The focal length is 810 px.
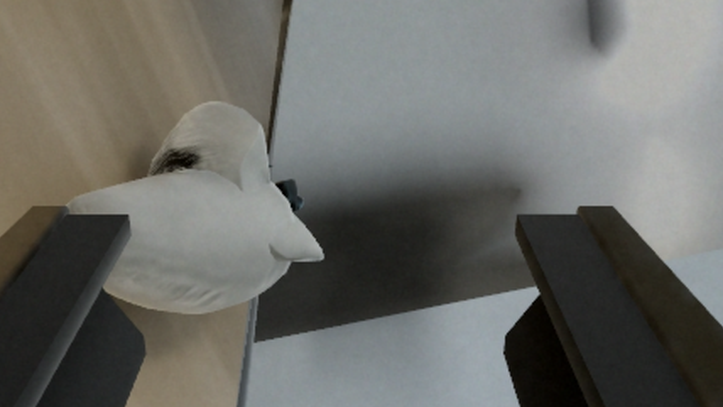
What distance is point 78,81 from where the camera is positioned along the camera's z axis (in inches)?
9.75

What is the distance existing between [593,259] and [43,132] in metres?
0.174

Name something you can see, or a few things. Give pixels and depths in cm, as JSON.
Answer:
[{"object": "white game controller", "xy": [213, 249], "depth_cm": 22.2}]

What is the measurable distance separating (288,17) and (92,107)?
1.268ft

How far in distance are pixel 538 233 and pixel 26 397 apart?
56mm

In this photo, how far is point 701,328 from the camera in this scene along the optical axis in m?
0.073

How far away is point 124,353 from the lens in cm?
9.8

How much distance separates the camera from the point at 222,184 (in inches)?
9.54

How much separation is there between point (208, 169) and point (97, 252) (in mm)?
168

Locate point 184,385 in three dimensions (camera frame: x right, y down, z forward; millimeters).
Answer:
(-61, 63, 277)

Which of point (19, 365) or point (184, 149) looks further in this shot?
point (184, 149)

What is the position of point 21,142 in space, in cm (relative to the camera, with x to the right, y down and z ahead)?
(-8.7, -1.6, 20.6)

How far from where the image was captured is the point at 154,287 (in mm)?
207

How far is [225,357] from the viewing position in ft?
1.067

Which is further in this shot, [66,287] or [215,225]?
[215,225]

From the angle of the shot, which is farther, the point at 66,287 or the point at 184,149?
the point at 184,149

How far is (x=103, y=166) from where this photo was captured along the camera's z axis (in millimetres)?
252

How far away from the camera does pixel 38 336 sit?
7.2 cm
